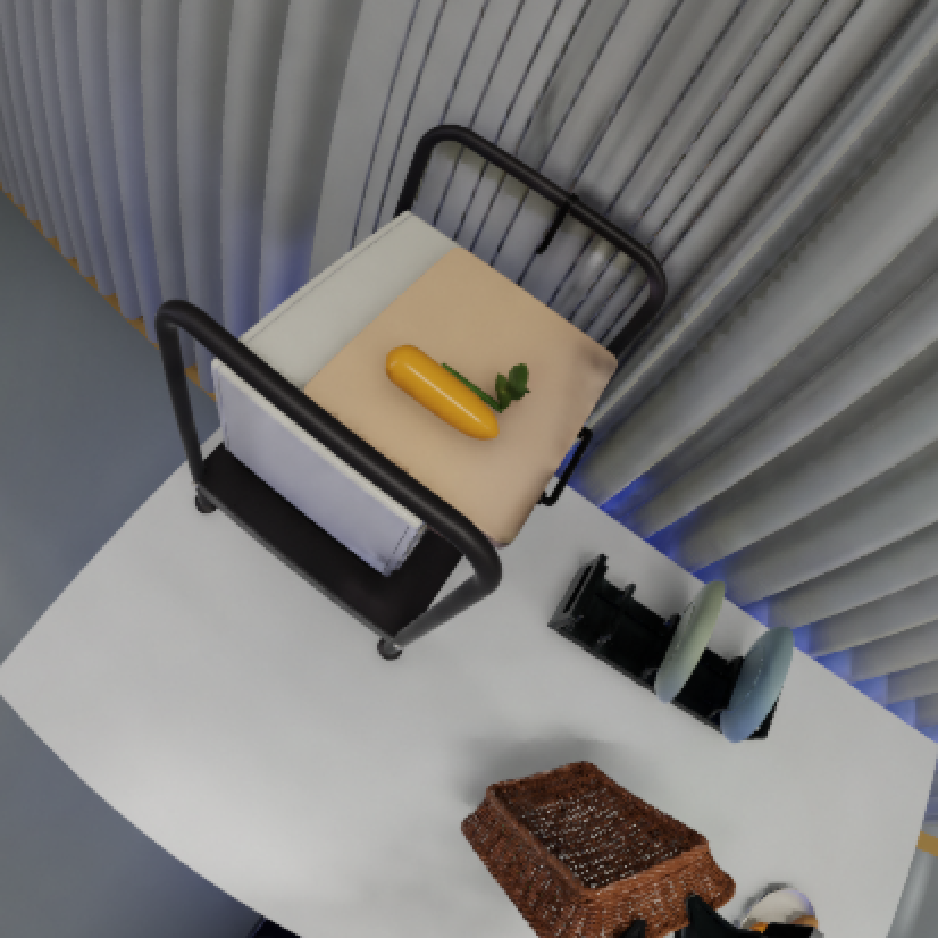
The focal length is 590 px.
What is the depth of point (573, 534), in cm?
91.7
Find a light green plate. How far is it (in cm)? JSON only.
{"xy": [668, 673], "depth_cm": 70.1}
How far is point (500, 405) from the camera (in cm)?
55.9
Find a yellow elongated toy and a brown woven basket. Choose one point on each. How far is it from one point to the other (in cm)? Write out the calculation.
Yellow elongated toy: at (409, 371), depth ≈ 51.3 cm
Brown woven basket: at (689, 859), depth ≈ 39.6 cm
Difference across the image ≈ 49.9 cm
Depth difference = 51.3 - 39.6 = 11.7 cm
Total distance = √(difference across the image² + depth difference²) = √(49.9² + 11.7²) = 51.3 cm
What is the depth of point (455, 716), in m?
0.706
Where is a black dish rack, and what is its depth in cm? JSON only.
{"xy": [625, 634], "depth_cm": 84.2}
